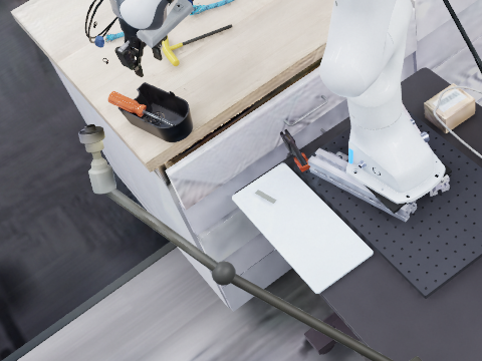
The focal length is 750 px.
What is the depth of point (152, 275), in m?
2.56
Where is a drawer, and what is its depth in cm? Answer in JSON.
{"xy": [236, 139], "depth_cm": 180.7}
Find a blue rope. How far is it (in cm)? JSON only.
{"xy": [202, 9], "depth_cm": 200.0}
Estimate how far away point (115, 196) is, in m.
1.29
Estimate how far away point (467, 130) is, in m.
1.75
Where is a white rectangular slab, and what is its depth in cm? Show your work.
Pixel: (288, 207)
Edges: (276, 248), (326, 204)
Span in the image = sqrt((326 - 276)^2 + (248 - 204)^2) = 67 px
True span: about 15.4 cm
Depth = focal length * true span / span in the image = 750 * 15.4 / 67 = 172.4 cm
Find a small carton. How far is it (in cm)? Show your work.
Pixel: (453, 110)
Edges: (442, 94), (467, 119)
Span in the image = sqrt((467 - 442)^2 + (119 - 94)^2) = 35 px
True span: about 8.2 cm
Depth = focal length * true span / span in the image = 750 * 8.2 / 35 = 175.7 cm
